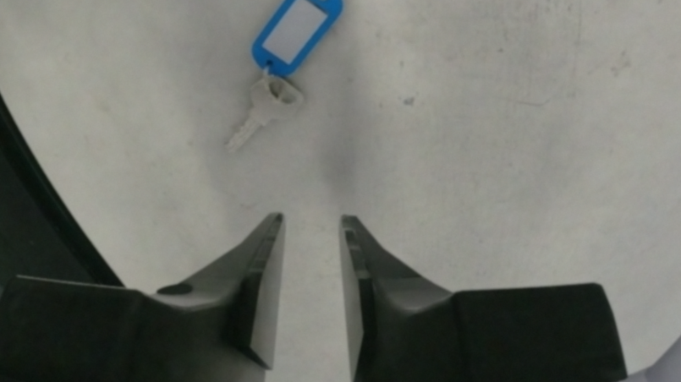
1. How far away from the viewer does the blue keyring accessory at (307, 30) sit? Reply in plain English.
I'd estimate 155 millimeters.
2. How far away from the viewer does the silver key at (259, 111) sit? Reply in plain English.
I'd estimate 181 millimeters.
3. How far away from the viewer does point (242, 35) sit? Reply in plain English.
I'd estimate 159 millimeters.
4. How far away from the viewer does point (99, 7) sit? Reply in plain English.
I'd estimate 142 millimeters.
